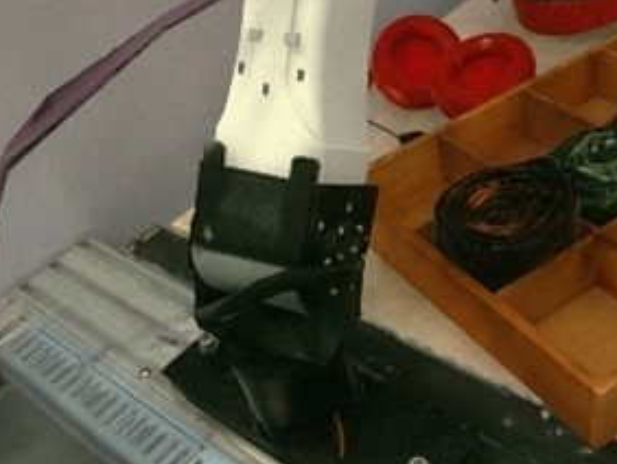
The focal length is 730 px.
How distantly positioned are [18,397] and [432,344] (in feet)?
1.052

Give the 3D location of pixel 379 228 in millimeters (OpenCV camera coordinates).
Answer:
(51, -1, 512)

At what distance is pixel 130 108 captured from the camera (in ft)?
2.158

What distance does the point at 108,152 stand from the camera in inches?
25.75

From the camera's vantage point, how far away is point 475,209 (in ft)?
1.507

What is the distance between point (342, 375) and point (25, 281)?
1.159 ft

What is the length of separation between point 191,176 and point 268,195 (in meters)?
0.401

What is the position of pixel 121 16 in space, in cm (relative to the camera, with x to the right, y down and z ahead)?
(-15.1, -17.4, 62.9)

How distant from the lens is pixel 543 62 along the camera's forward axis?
2.331ft

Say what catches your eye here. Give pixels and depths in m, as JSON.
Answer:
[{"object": "red headphones", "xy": [412, 79], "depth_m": 0.688}]

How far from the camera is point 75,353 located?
54.5 cm

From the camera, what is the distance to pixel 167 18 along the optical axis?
0.976 feet

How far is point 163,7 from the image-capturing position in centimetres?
65.4

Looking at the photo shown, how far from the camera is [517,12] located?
76.8 centimetres
